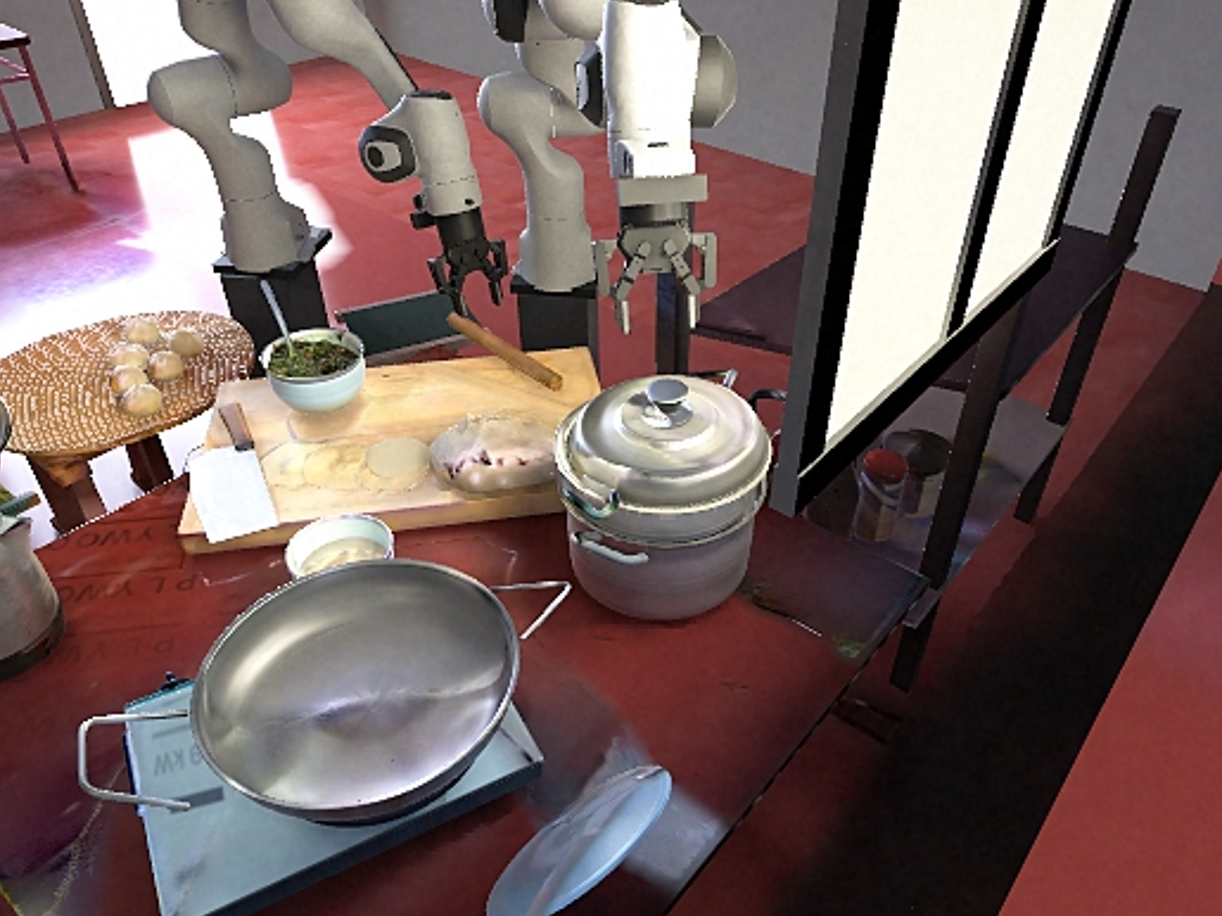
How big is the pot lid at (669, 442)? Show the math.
Physical span ≈ 23.7 cm
Opposite edges: (567, 442), (768, 442)
Span in the image = 768 - 567 = 201 px
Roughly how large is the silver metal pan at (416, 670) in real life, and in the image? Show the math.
Physical span ≈ 30.7 cm
Opposite edges: (202, 665), (507, 711)
Span in the image = √((507 - 202)² + (711 - 665)²) = 308 px
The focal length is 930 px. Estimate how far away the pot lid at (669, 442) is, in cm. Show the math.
Depth = focal length × physical span / span in the image = 930 × 23.7 / 201 = 109.7 cm
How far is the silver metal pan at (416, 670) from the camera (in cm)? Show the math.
Depth = focal length × physical span / span in the image = 930 × 30.7 / 308 = 92.7 cm
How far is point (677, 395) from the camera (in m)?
1.06
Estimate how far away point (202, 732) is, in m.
0.84
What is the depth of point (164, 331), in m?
1.84
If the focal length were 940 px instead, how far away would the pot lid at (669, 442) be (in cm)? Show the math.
Depth = focal length × physical span / span in the image = 940 × 23.7 / 201 = 110.8 cm
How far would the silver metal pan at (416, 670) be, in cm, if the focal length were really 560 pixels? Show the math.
Depth = focal length × physical span / span in the image = 560 × 30.7 / 308 = 55.8 cm
